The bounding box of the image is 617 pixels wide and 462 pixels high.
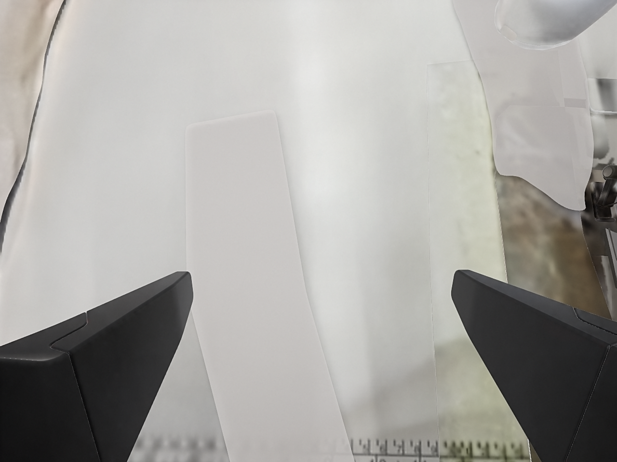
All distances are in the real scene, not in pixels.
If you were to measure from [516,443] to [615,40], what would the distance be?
12.26 inches

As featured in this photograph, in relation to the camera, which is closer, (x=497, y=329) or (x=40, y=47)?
(x=497, y=329)

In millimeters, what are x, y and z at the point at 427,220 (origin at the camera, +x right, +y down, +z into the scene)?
(81, -7, 230)

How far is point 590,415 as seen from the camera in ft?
0.214

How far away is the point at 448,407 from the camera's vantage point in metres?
0.204

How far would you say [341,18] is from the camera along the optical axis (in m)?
0.263

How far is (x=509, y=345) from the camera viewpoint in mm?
86

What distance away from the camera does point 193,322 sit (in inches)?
8.22

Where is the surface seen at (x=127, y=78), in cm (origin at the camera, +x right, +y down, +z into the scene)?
(-13.1, -11.1, 24.4)

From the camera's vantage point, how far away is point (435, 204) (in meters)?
0.232

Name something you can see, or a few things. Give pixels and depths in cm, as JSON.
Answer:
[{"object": "white fabric panel", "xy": [230, 270], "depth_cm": 21.4}]

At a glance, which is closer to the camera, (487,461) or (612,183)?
(487,461)

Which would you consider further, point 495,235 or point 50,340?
point 495,235

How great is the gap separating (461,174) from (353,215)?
0.272ft

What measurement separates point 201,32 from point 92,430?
0.890ft

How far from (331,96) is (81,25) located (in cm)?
19.5

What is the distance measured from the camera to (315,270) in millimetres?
219

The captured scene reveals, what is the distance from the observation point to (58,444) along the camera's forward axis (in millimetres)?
57
